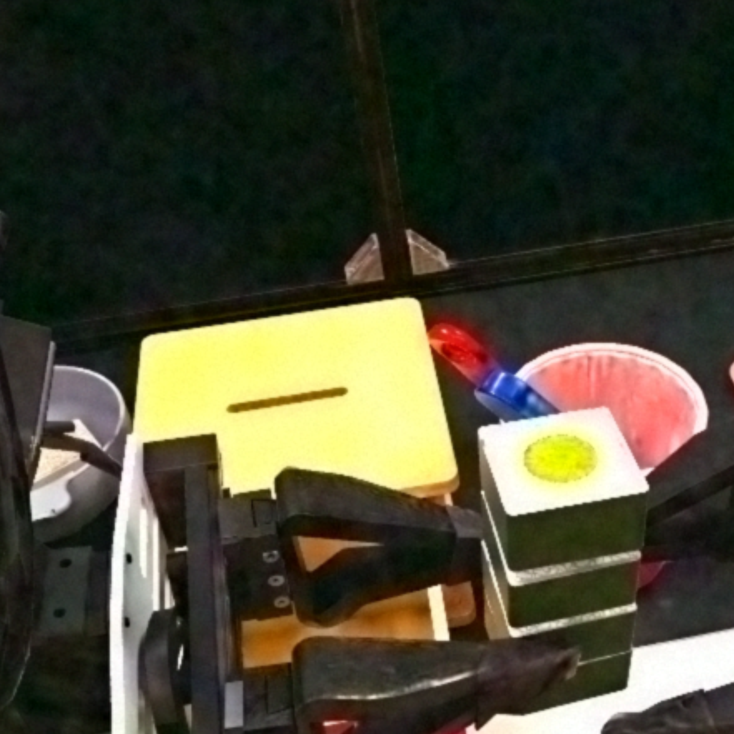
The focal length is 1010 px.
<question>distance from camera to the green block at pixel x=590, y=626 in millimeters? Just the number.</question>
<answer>271</answer>
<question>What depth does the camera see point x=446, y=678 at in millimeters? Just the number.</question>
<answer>251</answer>
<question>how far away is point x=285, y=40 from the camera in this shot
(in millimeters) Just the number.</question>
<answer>672</answer>
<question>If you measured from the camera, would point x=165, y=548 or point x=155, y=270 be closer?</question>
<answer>point x=165, y=548</answer>
